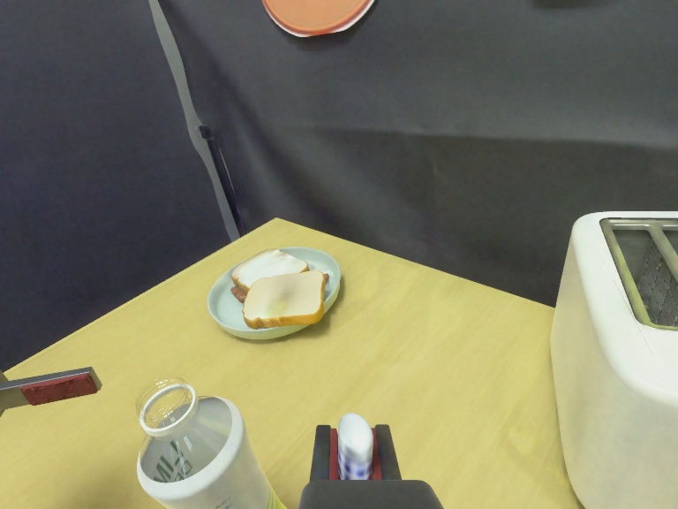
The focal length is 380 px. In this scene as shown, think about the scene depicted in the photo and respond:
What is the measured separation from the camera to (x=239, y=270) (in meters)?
0.63

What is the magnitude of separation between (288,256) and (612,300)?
0.46 m

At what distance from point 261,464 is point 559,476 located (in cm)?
27.4

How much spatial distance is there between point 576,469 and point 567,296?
0.464ft

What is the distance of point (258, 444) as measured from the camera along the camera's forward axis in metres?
0.40

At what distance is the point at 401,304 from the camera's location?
54.8 cm

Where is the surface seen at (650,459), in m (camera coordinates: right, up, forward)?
(0.191, -0.126, 0.235)

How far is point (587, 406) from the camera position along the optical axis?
270mm

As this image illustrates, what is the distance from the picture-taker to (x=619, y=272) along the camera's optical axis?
11.56 inches

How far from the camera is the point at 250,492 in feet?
0.79

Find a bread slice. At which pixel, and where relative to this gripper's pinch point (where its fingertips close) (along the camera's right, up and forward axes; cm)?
(266, 302), offset (-10.5, 0.6, 37.8)

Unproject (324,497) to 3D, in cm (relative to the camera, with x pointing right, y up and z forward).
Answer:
(-0.2, -3.9, 6.1)

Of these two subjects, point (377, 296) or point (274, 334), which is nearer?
point (274, 334)

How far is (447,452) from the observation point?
0.36 meters

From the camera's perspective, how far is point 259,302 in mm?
525

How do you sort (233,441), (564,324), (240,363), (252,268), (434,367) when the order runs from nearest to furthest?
(233,441) → (564,324) → (434,367) → (240,363) → (252,268)

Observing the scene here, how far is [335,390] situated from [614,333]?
0.29 metres

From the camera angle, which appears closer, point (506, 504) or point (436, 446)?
point (506, 504)
